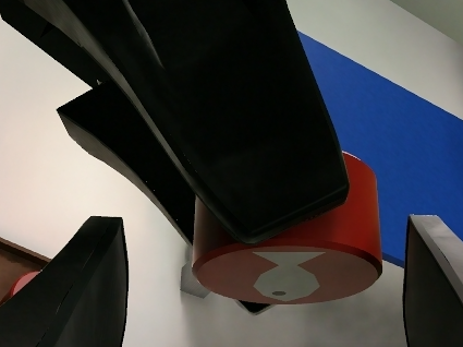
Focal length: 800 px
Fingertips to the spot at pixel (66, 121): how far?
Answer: 7.2 cm
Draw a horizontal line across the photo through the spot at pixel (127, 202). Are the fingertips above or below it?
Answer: below
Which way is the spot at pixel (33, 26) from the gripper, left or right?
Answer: left
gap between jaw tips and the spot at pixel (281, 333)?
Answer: 41.6 cm
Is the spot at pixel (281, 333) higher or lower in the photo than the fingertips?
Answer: lower
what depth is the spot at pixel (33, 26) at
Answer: 19.4 cm
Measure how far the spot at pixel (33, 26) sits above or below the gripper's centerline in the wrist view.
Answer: up 2.9 cm
